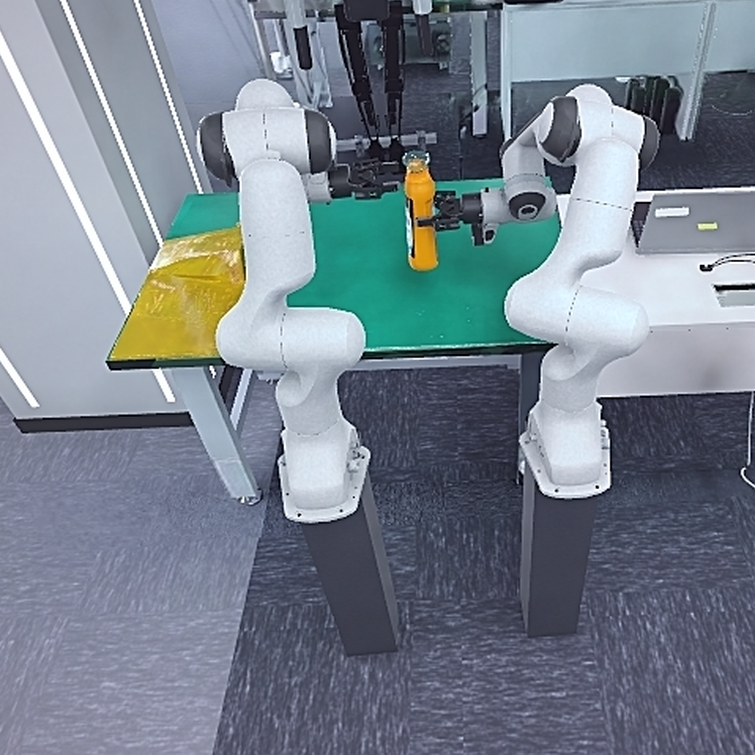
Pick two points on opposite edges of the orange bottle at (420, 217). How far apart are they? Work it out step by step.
True span ≈ 25.0 cm
Edge pixels: (418, 173), (424, 271)
Apparent span = √((424 - 418)² + (271 - 173)²) = 98 px
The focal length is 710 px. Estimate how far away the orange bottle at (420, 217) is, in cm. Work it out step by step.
Distance from the camera = focal length · true span / apparent span = 710 · 25.0 / 98 = 181.1 cm
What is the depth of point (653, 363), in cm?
188.3
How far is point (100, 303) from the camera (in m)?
2.197
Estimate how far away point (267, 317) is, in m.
1.172
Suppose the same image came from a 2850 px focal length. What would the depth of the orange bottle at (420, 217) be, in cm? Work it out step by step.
Distance from the camera = focal length · true span / apparent span = 2850 · 25.0 / 98 = 727.0 cm
